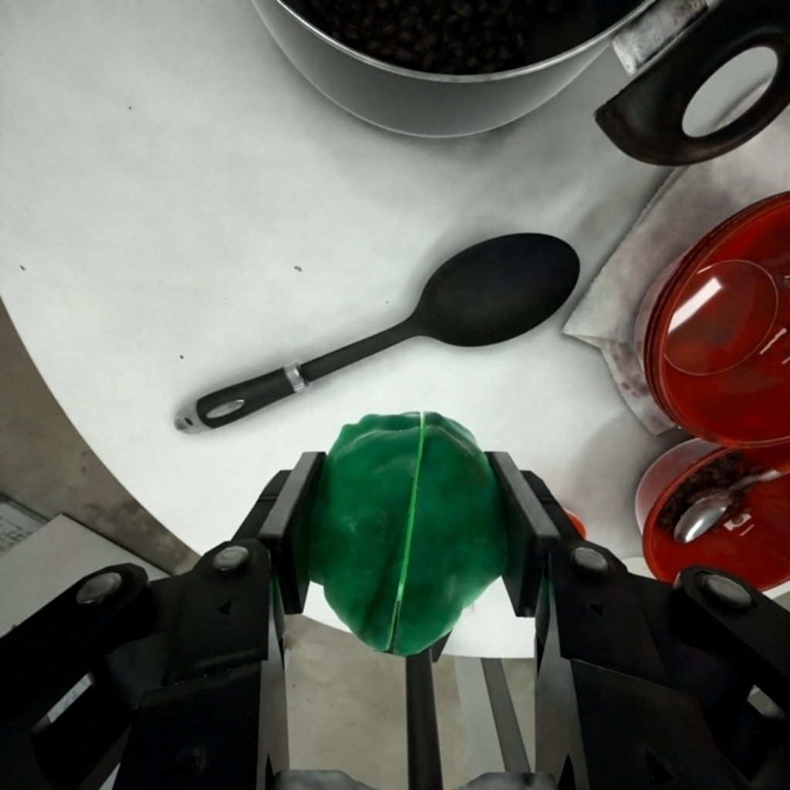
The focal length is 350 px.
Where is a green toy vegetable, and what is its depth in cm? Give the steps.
Pixel: (369, 464)
Endpoints: (348, 628), (373, 413)
Size in pixels = sqrt((373 - 348)^2 + (628 - 413)^2) = 216 px
Real size: about 5.1 cm
Depth = focal length * real size / size in pixels = 350 * 5.1 / 216 = 8.3 cm
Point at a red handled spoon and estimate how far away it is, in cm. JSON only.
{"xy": [709, 504], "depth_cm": 32.8}
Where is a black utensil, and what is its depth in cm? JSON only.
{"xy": [527, 281], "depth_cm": 25.8}
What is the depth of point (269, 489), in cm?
8.8
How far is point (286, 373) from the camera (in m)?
0.27
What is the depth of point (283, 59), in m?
0.23
